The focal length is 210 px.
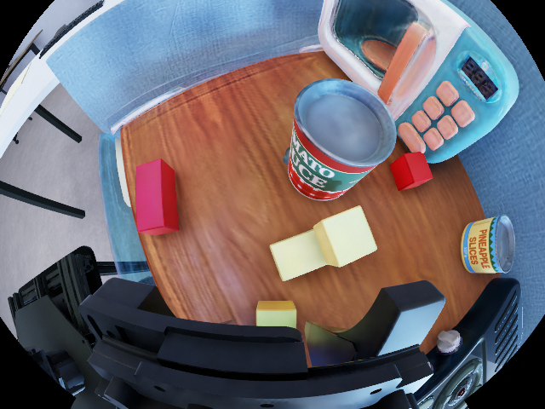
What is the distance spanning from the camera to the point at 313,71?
22.1cm

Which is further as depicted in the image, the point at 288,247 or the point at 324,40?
the point at 324,40

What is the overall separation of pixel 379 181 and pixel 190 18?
0.38 metres

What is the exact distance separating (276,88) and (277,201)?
0.443 feet

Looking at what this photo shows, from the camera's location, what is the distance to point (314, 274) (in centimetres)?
16.8

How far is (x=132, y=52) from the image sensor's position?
225 millimetres

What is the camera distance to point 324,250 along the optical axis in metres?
0.14

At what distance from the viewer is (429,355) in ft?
0.45

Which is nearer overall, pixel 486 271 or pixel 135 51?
pixel 486 271

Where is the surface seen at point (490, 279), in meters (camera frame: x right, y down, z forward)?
(0.312, 0.106, 0.159)

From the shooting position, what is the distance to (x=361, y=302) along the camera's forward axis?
162 mm

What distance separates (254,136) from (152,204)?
0.11 meters

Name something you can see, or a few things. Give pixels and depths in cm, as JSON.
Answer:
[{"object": "stove knob", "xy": [452, 338], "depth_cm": 12.3}, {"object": "long red block", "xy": [164, 216], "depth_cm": 15.0}, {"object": "yellow block", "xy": [305, 260], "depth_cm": 14.3}, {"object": "tomato sauce can", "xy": [318, 157], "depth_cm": 11.4}]

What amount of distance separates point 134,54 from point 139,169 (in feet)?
0.87

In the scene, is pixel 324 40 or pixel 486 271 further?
pixel 324 40

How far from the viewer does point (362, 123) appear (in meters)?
0.12

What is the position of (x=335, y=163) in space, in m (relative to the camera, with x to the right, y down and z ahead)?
(0.035, -0.023, 0.109)

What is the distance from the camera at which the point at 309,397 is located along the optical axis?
0.02 metres
